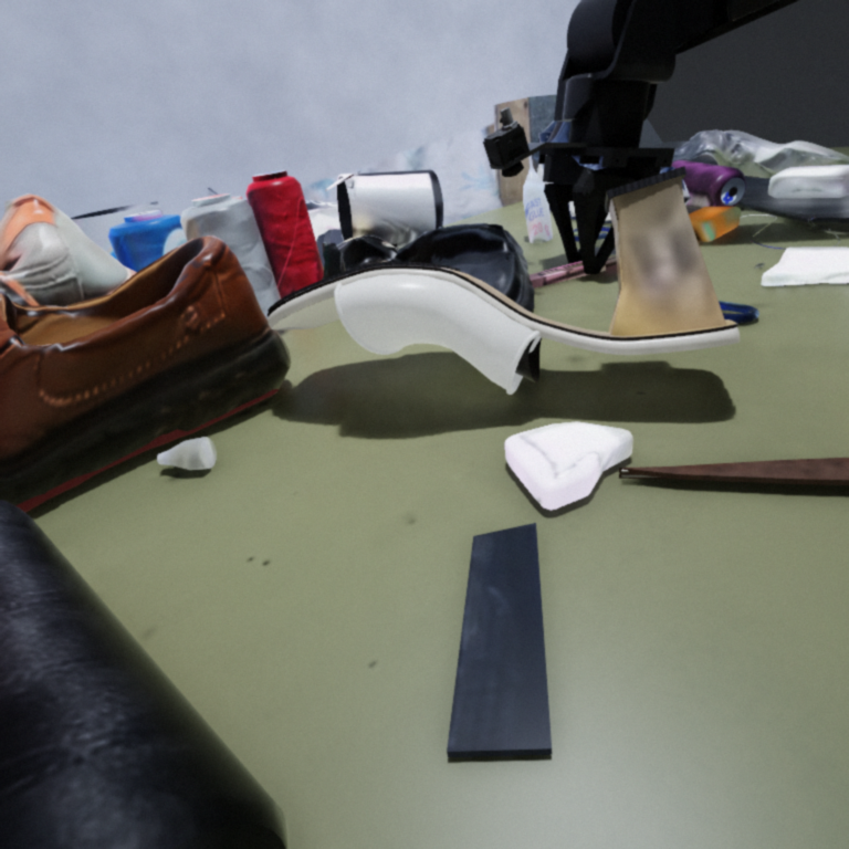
**Question:** Check whether the width of the dark flat bar at (485, 724) is under 1 centimeter. Reply YES or NO.
**Answer:** NO.

**Question:** Which one is more distant from the lens: the large scissors at (825, 467) or the pink thread snips at (559, 275)?
**Answer:** The pink thread snips.

**Question:** Measure the straight-line distance from the large scissors at (825, 467) to the white high heeled shoe at (390, 293). Use centimetres.
**Answer:** 19.3 centimeters.

**Question:** The dark flat bar at (485, 724) and the white high heeled shoe at (390, 293): which one is nearer to the camera?
**Answer:** The dark flat bar.

**Question:** In the actual world, the dark flat bar at (485, 724) is how far from the pink thread snips at (559, 275) in centimetres?
**Answer:** 40.4 centimeters.

